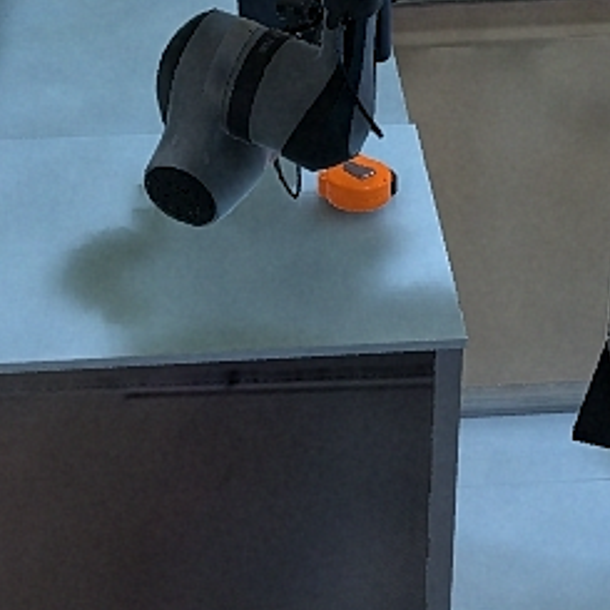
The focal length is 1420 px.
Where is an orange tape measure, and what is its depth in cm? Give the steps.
Location: (357, 192)
Edge pixels: (319, 183), (398, 183)
Span in the image = 398 - 319 = 79 px
True span ≈ 8.0 cm
Depth = focal length · true span / span in the image = 1420 · 8.0 / 79 = 143.8 cm
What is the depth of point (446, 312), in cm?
128.2
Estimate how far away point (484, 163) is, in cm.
218.7
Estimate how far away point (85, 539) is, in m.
1.368
